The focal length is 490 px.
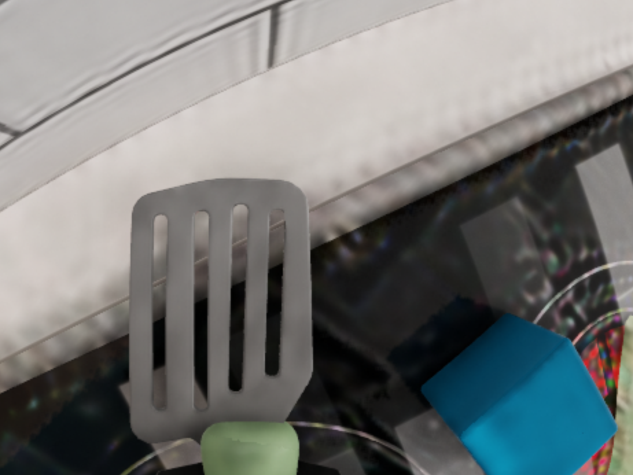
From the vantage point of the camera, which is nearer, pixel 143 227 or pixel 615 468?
pixel 143 227

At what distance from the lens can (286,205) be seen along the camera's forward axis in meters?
0.082

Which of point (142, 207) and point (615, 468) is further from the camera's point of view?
point (615, 468)

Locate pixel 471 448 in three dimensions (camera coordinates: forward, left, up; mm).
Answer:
(88, -31, -40)

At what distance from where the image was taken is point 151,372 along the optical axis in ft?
0.267

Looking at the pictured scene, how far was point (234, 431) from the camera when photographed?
78mm

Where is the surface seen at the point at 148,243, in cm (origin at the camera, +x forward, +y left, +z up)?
(8.1, 2.8, -0.1)

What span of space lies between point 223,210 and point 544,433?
7.8cm

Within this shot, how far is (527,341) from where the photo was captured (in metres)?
0.100

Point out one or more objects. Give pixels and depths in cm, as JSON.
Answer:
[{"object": "spatula", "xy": [258, 471], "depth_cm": 7.5}, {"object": "blue cube", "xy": [541, 435], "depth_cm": 8.9}]

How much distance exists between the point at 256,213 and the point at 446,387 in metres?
0.061

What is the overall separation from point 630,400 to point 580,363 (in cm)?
5.9

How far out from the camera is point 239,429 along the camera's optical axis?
0.079 metres

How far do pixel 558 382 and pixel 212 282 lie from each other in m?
0.071

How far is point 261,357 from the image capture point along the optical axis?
0.083 m

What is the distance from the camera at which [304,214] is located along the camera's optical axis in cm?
8.3

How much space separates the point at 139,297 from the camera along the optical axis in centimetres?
8.1
